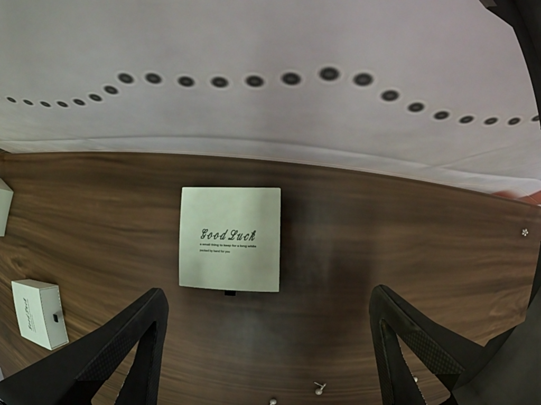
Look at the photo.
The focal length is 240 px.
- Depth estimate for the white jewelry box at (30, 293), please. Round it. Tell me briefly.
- Roughly 7 inches.
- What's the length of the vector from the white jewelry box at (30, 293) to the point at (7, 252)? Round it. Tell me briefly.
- roughly 6 inches
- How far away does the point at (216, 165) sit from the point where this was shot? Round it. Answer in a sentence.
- The point at (216, 165) sits about 9 inches away.
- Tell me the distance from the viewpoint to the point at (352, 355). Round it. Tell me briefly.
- Close to 8 inches.
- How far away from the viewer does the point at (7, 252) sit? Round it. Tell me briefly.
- Depth: 8 inches.
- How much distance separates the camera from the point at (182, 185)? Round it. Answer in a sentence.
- The point at (182, 185) sits about 9 inches away.
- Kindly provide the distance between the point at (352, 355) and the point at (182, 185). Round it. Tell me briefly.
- Close to 9 inches.
